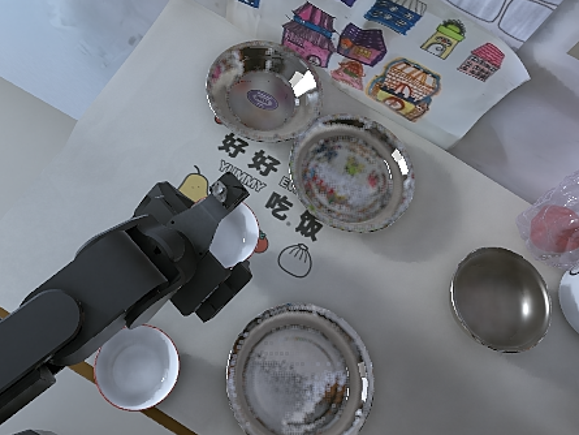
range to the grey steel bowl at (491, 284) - 75.5 centimeters
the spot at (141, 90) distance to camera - 75.4 centimeters
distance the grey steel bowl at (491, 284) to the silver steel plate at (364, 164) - 21.4 centimeters
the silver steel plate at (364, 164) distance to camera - 78.0 centimeters
